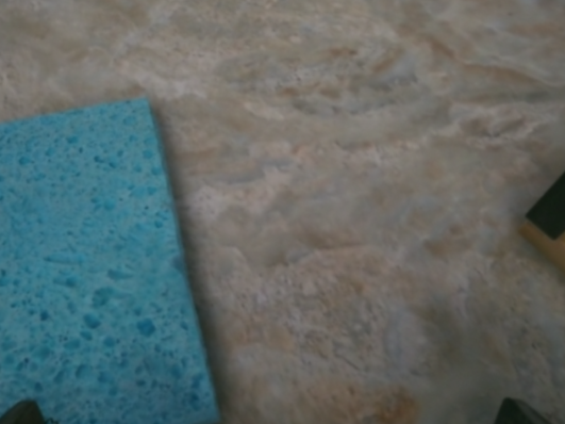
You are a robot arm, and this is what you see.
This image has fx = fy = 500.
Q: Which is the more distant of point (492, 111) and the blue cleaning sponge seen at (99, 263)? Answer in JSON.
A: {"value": "point (492, 111)"}
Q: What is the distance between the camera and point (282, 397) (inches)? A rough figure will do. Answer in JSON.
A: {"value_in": 6}
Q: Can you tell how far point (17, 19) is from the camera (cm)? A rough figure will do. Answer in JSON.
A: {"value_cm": 23}
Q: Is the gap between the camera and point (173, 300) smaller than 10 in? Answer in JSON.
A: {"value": true}
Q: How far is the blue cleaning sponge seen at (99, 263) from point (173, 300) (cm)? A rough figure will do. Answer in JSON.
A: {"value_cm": 3}
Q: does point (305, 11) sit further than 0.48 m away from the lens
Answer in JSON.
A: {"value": false}
